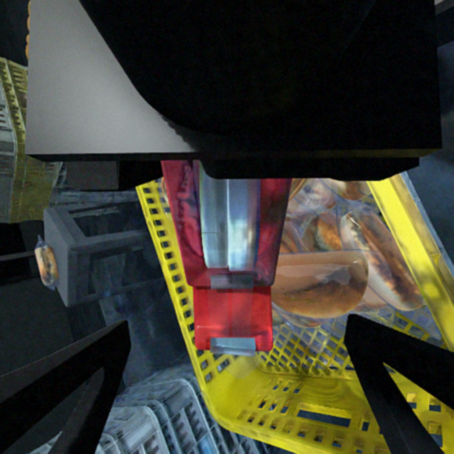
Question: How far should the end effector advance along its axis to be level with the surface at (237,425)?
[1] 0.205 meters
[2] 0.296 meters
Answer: [1]

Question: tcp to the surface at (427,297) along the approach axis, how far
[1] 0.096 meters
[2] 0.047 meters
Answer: [1]

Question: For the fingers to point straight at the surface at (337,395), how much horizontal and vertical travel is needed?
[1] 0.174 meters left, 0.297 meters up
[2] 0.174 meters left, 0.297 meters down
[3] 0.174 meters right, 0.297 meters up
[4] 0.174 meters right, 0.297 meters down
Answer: [4]

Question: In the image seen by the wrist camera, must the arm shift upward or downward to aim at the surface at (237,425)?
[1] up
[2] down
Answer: [2]

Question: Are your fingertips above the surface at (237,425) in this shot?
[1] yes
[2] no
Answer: [1]

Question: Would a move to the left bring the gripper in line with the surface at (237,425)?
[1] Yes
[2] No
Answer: [2]

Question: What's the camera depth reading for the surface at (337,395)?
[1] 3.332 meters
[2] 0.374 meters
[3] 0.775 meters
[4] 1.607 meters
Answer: [2]

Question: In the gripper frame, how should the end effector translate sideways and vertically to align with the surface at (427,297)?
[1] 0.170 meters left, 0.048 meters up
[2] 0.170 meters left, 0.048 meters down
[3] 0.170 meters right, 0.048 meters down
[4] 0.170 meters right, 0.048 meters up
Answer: [3]

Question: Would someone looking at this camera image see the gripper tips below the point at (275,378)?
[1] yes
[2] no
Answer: [2]

